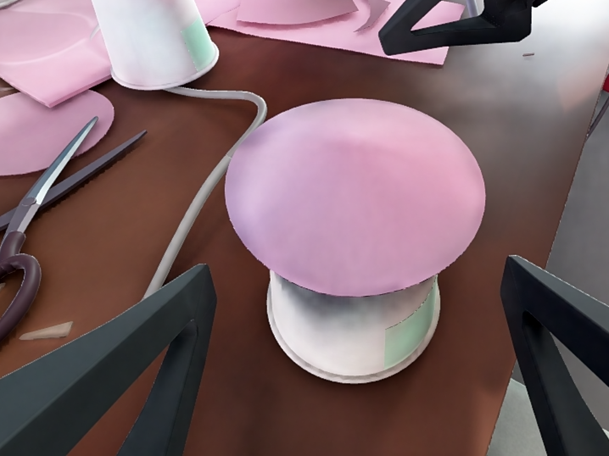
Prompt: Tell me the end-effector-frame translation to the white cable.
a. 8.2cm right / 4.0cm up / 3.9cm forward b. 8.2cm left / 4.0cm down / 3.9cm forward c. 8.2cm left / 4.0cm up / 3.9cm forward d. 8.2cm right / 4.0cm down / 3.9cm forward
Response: b

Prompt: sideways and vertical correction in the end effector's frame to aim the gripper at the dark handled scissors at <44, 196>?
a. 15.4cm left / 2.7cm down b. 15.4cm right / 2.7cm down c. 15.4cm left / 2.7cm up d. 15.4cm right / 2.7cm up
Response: a

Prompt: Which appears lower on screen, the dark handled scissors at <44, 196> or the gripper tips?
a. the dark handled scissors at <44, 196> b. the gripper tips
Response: b

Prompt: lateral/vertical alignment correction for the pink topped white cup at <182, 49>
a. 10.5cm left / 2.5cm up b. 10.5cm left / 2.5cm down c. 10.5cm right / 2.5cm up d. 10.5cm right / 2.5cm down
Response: a

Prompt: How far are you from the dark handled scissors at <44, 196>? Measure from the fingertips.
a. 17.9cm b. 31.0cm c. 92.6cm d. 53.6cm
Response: a

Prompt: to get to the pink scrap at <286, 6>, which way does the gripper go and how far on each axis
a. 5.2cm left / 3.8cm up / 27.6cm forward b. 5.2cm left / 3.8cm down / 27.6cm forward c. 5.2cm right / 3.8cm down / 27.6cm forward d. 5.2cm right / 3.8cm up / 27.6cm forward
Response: a

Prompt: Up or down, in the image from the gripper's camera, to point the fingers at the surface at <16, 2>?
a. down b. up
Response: b

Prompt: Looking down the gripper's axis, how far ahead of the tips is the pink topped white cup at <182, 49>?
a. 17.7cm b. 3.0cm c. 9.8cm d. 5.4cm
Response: a

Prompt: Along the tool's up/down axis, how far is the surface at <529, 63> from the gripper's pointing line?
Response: 0.9cm up

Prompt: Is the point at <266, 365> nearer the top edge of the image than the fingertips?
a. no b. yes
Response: a

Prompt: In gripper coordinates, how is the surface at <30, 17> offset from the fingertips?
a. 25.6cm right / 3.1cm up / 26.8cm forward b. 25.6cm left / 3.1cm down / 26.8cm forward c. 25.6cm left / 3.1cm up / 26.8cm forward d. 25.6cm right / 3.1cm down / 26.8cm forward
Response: c

